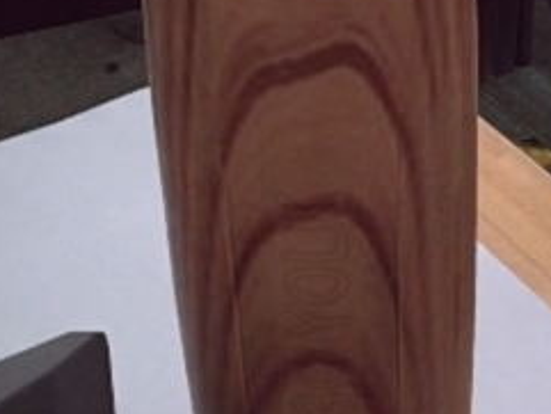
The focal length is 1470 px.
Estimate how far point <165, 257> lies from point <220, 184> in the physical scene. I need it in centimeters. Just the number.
57.8
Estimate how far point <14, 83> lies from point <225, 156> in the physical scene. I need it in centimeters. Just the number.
186.2
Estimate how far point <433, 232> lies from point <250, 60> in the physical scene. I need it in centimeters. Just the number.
2.0
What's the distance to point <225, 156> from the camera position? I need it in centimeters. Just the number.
10.1
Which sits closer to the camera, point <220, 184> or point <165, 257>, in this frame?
point <220, 184>
